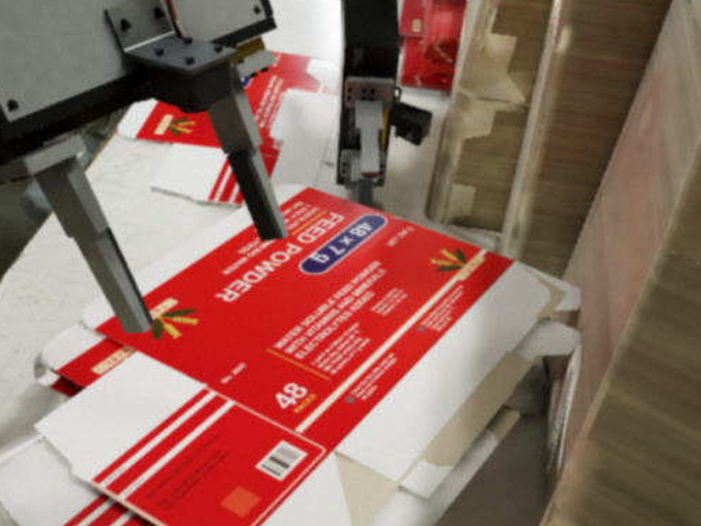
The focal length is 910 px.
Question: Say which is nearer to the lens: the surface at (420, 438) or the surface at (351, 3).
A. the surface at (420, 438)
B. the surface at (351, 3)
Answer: A

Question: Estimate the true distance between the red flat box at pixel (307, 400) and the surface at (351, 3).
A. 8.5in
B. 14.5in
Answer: B

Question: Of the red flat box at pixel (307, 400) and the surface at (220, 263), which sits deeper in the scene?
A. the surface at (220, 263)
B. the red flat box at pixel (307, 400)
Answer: A

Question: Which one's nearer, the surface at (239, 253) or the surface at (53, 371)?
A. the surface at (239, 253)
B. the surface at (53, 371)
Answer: B

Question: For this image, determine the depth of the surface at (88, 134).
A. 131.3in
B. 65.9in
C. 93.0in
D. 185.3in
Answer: B

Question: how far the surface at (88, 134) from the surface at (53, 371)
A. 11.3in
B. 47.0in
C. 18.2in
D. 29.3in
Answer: B

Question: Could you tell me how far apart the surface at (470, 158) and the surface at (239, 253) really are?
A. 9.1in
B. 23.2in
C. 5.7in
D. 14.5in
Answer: A

